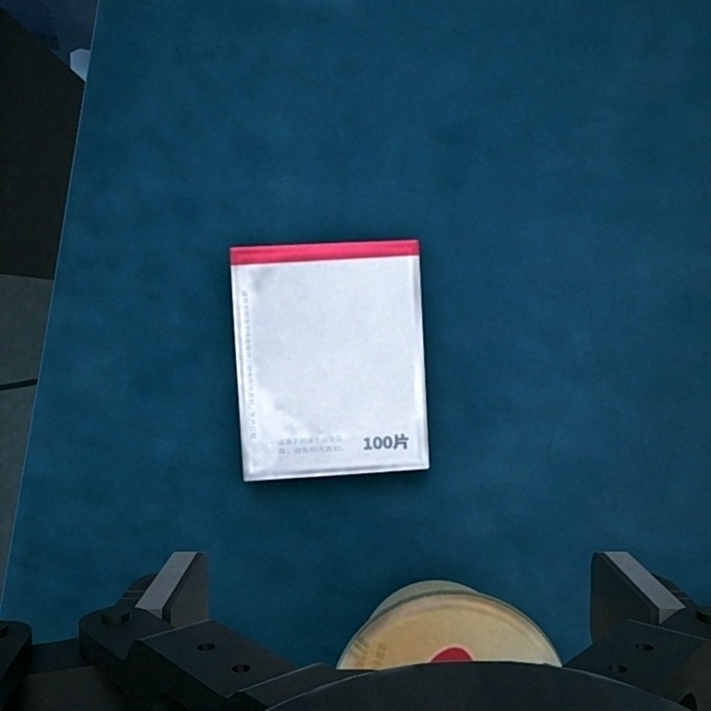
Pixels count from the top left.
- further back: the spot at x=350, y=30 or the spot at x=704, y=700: The spot at x=350, y=30.
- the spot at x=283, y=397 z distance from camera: 29.4 centimeters.
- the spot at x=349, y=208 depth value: 30.9 centimeters.
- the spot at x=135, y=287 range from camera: 31.0 centimeters.
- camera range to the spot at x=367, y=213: 30.9 centimeters.
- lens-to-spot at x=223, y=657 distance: 11.4 centimeters.
